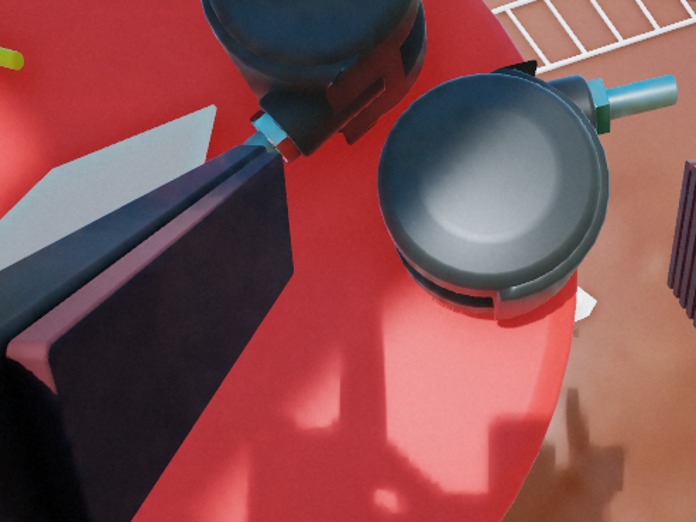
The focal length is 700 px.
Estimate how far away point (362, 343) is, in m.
0.191
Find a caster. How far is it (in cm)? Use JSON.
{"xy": [487, 153], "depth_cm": 15.0}
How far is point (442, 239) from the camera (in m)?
0.149
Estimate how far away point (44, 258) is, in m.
0.065
